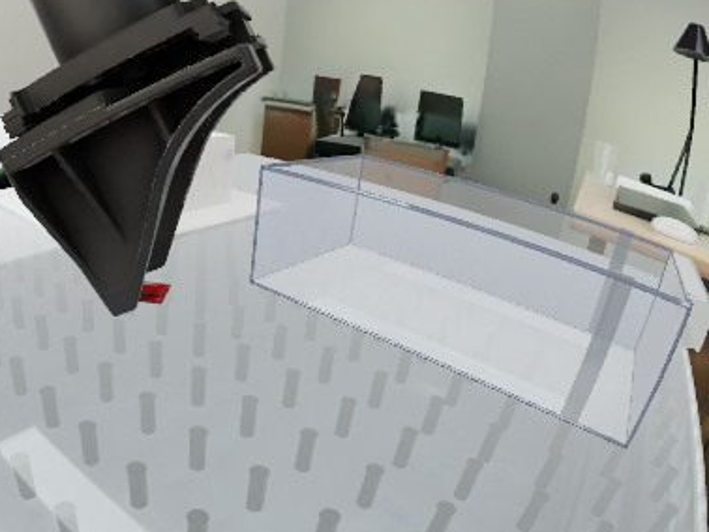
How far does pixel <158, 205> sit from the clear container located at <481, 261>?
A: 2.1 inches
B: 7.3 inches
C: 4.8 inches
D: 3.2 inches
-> C
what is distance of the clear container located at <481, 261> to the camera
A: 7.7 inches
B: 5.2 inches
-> A
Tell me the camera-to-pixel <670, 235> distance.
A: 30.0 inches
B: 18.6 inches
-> A
